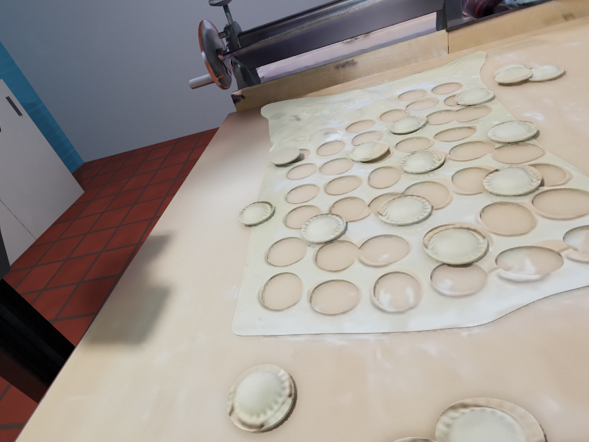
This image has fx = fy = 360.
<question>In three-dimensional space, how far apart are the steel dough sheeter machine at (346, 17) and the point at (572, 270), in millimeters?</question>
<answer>About 665 mm.</answer>
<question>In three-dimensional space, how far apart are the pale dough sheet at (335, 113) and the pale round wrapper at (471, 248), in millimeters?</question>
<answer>About 403 mm.</answer>
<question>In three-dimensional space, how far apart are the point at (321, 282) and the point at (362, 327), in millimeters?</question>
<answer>About 62 mm.</answer>
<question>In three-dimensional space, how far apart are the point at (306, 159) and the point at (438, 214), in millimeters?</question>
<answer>About 228 mm.</answer>
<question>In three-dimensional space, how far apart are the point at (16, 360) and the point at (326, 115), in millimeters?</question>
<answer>About 759 mm.</answer>
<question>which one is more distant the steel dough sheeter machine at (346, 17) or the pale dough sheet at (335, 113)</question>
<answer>The steel dough sheeter machine.</answer>
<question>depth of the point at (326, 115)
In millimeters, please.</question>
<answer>About 648 mm.</answer>
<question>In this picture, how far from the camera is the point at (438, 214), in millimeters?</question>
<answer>About 358 mm.</answer>
